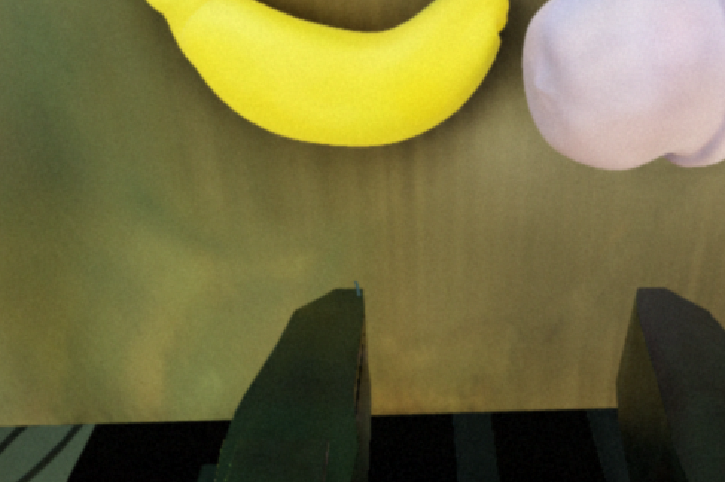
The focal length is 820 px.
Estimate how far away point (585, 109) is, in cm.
13.6
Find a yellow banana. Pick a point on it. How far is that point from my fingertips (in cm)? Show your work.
Where the fingertips would meet: pixel (497, 345), depth ≈ 13.9 cm
Yellow banana: pixel (349, 107), depth ≈ 15.3 cm
Ahead = object depth - fingertip depth = 15.3 - 13.9 = 1.4 cm
Right of the fingertips ≈ -2.7 cm
Down from the fingertips ≈ -4.4 cm
Distance = √(ahead² + right² + down²) = √(1.4² + (-2.7)² + (-4.4)²) = 5.3 cm
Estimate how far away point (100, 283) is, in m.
0.196
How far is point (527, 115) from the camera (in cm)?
17.7
